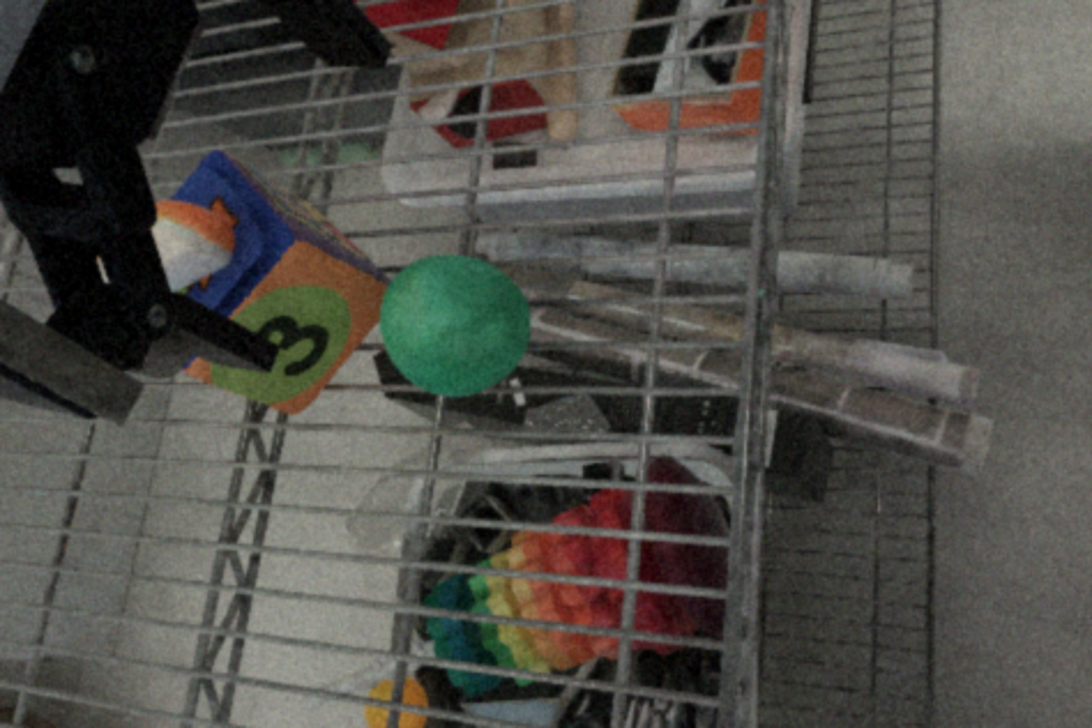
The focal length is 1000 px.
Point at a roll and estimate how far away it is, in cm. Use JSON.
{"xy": [851, 282], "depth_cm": 96.4}
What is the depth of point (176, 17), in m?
0.221
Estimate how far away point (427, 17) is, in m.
0.846
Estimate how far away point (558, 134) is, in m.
0.976
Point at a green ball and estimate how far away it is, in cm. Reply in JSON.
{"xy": [464, 328], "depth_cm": 40.7}
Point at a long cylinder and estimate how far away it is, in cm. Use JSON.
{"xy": [851, 351], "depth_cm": 94.8}
